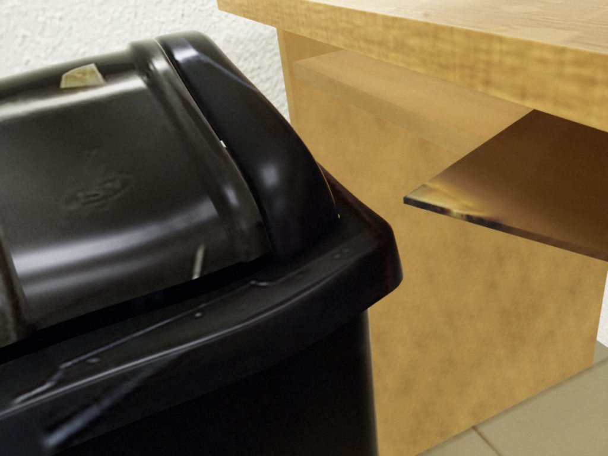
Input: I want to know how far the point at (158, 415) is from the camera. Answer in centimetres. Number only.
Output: 32.6
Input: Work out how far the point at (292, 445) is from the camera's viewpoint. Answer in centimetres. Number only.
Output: 38.3
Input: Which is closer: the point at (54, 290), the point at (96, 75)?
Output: point at (54, 290)
